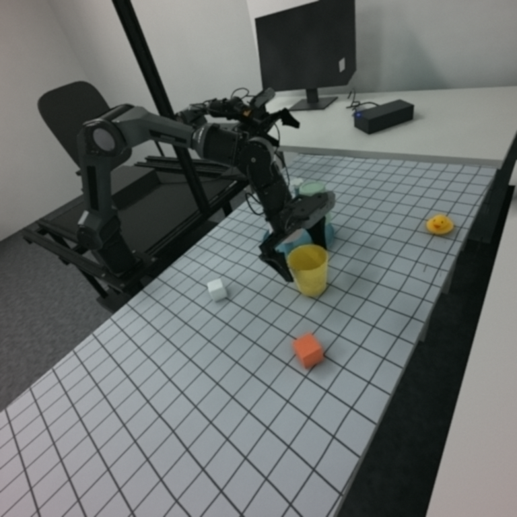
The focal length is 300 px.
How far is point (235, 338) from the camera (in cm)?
57.2
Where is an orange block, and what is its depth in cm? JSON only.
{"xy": [307, 342], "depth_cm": 48.8}
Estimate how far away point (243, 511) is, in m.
0.372
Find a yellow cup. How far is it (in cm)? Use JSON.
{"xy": [312, 280], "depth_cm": 56.5}
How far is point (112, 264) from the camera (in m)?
0.759
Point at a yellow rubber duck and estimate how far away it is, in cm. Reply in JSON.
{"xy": [434, 225], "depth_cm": 63.8}
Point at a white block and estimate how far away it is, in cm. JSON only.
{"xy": [217, 294], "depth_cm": 64.8}
